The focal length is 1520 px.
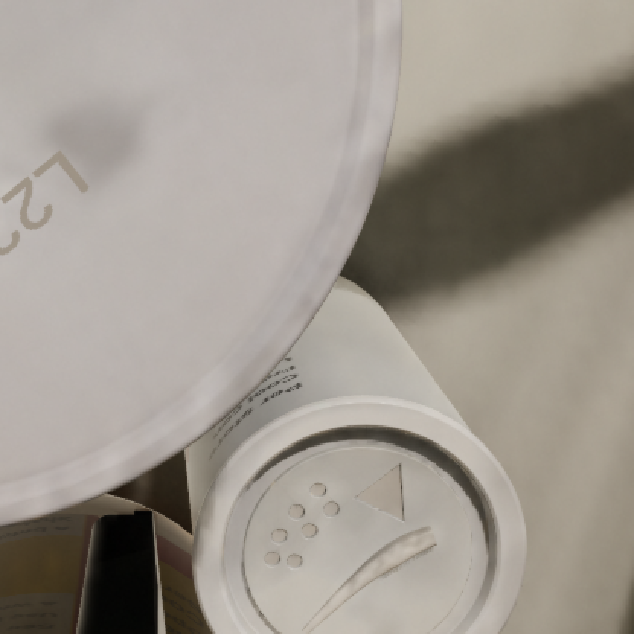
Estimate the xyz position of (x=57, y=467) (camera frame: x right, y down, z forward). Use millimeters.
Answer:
(-23, 13, 132)

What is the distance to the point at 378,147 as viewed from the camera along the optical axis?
0.422 feet

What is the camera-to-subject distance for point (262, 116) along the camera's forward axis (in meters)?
0.13

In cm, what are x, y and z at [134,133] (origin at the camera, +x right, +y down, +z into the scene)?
(-1.5, -1.5, 12.7)

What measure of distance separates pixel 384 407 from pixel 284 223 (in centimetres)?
5.8

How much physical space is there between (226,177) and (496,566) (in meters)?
0.08

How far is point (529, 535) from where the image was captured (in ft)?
0.94

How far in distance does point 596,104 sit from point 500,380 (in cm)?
5.1

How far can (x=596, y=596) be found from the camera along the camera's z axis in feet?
0.95

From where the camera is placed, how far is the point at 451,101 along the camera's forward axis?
266 mm

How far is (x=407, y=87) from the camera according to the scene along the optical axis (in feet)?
0.87

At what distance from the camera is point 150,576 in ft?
0.47

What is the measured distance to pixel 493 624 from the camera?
0.19 m
